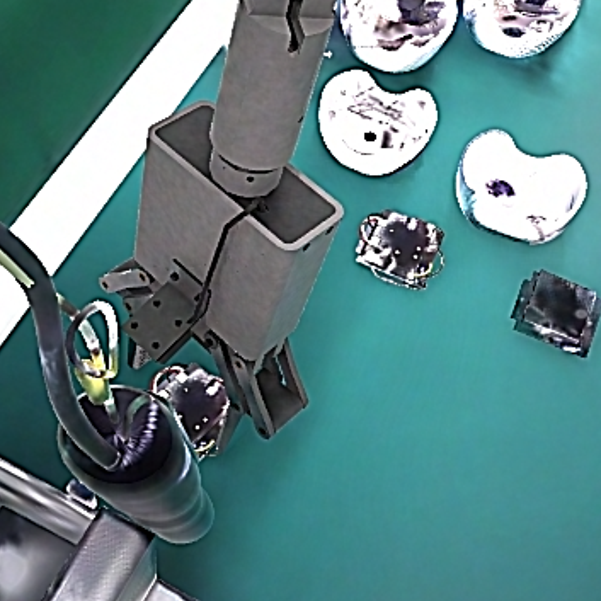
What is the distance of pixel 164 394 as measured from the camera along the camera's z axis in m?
0.635

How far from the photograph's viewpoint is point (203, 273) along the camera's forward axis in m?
0.501

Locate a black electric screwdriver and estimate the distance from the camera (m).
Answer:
[157, 453], 0.346 m

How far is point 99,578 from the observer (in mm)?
436

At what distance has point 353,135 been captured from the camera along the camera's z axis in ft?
2.529

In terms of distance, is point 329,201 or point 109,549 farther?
point 329,201

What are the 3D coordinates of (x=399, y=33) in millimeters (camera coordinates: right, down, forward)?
(84, -227, 828)

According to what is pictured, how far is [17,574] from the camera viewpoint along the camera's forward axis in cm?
49.0

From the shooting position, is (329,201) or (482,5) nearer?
(329,201)

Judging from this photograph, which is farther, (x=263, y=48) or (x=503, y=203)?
(x=503, y=203)

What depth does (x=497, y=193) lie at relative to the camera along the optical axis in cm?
75.6

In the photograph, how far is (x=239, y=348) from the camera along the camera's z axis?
1.692ft

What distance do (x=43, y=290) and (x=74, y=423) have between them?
0.072 metres

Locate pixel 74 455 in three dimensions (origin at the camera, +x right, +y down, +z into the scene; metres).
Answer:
(-0.077, 0.052, 0.345)

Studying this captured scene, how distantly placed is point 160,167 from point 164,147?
0.49 inches

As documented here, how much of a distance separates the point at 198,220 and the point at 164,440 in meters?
0.157

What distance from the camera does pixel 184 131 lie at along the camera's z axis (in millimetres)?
478

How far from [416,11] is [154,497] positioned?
557mm
